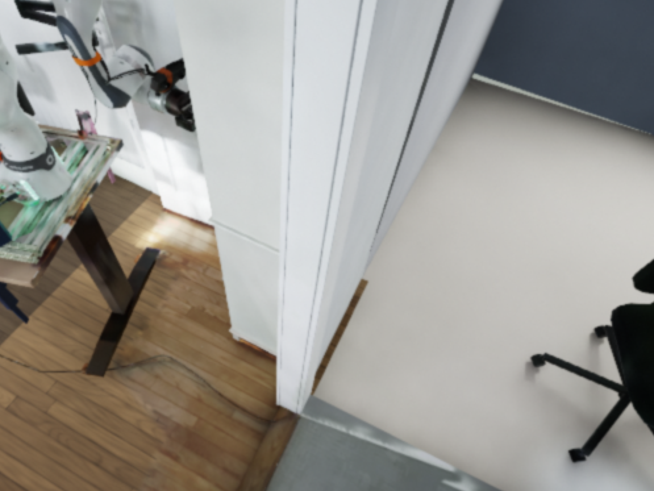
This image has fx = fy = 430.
The scene depth at the point at (182, 271) is 2.1 metres.
How much farther the point at (404, 234) is than the point at (441, 354) from the camera: 0.4 metres.
The real-world distance between the point at (161, 428) and the point at (182, 271) is approximately 0.7 metres.
The distance between the lens and the point at (438, 411) is 1.8 metres.
In this photo, of the point at (161, 428) and the point at (187, 190), the more distant one is the point at (187, 190).
